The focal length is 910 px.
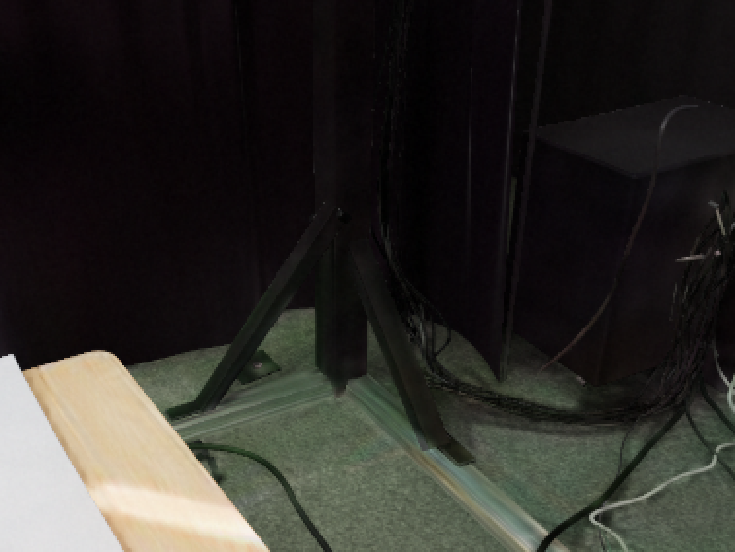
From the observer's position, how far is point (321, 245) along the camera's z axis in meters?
1.686

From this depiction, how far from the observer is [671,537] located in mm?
1546

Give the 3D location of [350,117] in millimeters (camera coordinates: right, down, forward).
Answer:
(-33, -274, 1621)

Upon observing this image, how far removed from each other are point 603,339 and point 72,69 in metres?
1.137

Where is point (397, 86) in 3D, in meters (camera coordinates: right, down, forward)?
(0.049, -0.341, 1.709)

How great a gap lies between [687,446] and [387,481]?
1.831ft

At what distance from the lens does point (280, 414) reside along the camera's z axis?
180.5cm

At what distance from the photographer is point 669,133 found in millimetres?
1901

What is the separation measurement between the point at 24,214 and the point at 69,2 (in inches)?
16.01

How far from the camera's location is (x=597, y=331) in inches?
73.20

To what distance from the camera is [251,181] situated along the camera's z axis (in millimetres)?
1960

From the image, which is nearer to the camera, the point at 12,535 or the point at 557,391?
the point at 12,535

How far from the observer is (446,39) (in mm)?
1862

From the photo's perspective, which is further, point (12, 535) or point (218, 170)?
point (218, 170)

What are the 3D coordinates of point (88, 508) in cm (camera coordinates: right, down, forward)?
(-20.5, 17.2, 64.4)

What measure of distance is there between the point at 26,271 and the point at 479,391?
3.084ft

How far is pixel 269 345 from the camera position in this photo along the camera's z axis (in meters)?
2.042

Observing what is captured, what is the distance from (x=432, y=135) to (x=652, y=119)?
435 millimetres

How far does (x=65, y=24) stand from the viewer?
5.393ft

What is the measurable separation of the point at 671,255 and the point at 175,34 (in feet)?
3.361
